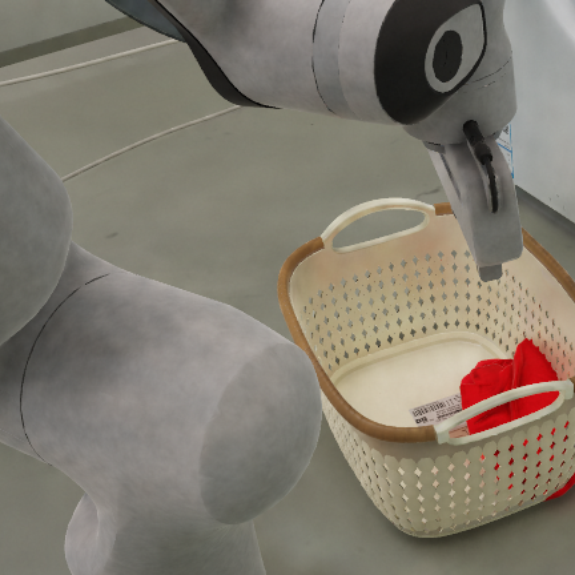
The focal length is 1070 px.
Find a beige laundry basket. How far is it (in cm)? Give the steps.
Pixel: (382, 415)
Edges: (391, 198), (523, 509)
Apparent size = sqrt((523 - 391)**2 + (509 - 198)**2) = 338 px
True size ~ 31.7 cm
Distance from the camera = focal length * true size / apparent size = 1070 * 31.7 / 338 = 100.4 cm
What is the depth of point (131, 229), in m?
1.32
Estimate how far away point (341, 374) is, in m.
1.06
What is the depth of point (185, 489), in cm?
49.4
